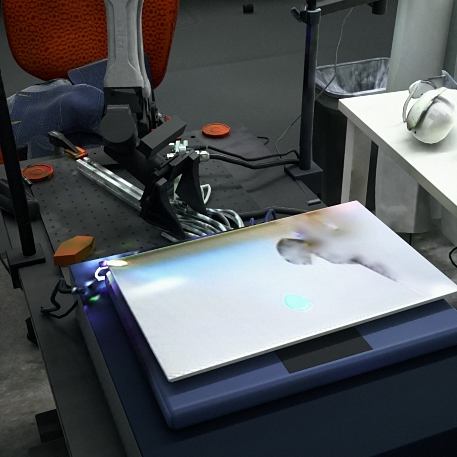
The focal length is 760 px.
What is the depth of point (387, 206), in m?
2.49
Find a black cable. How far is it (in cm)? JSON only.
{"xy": [217, 156], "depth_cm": 143.7}
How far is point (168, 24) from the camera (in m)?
2.06
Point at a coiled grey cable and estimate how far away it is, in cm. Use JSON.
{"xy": [183, 220], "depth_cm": 130.7}
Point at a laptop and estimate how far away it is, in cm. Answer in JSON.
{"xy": [212, 351], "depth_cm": 87.4}
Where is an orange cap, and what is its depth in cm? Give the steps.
Position in the image: (216, 128)
Edge pixels: (202, 130), (229, 130)
Span in pixels = 229 − 202 = 27 px
Physical span ≈ 6.2 cm
Depth = focal length × physical span ÷ span in pixels = 760 × 6.2 ÷ 27 = 174.5 cm
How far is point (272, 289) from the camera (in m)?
0.97
